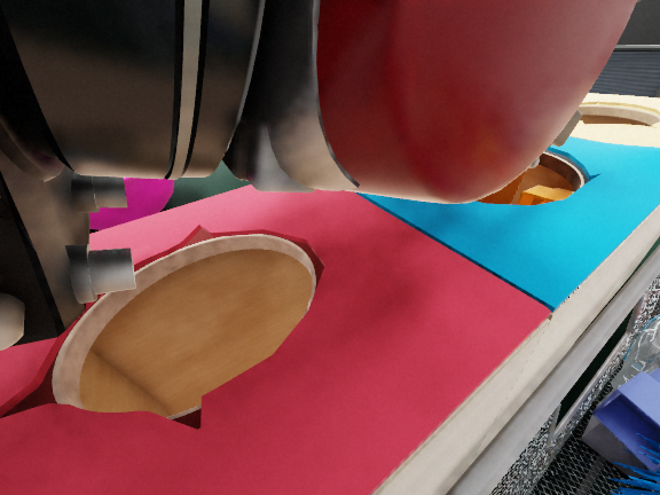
The spot at pixel (555, 297) and the purple blue block seen at (652, 410) differ in depth, and the closer of them is the spot at pixel (555, 297).
From the viewpoint of this photo, the mesh bin seen at (520, 434) is 9.4 cm away.
Looking through the camera, the crushed clear plastic bottle seen at (645, 351) is about 12.9 cm away.
In camera coordinates, the spot at pixel (281, 308) has a depth of 17.9 cm.
The z-distance from the camera to the spot at pixel (560, 0) is 2.3 cm.
For the spot at pixel (312, 243) versus the spot at pixel (240, 261), the deeper object is the spot at pixel (240, 261).
The camera is separated from the spot at pixel (374, 291) by 7.0 cm.
From where the picture was taken, the spot at pixel (539, 401) is about 10.0 cm away.
